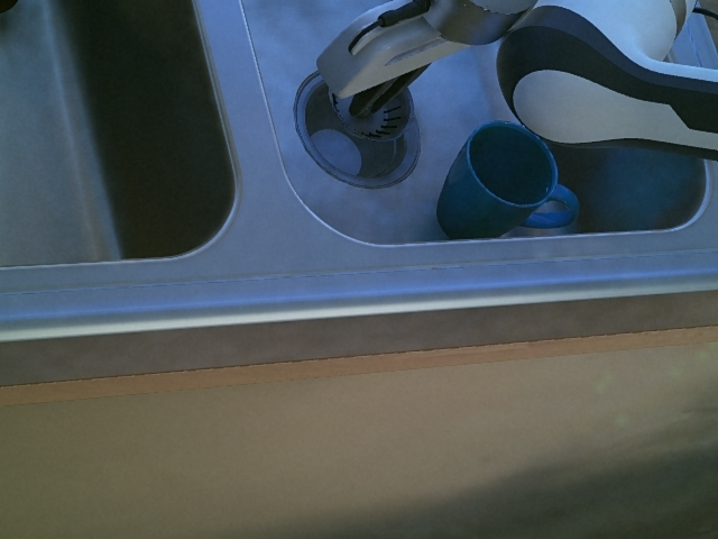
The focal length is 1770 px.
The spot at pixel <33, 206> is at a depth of 4.3 ft.
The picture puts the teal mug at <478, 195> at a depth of 4.6 ft.
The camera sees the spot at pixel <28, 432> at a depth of 3.7 ft.
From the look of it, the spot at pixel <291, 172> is 4.7 ft from the camera.
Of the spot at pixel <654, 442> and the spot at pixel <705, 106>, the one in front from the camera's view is the spot at pixel <705, 106>.
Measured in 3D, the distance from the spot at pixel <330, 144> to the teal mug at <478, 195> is 0.6 ft.
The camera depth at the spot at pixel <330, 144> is 5.0 ft.
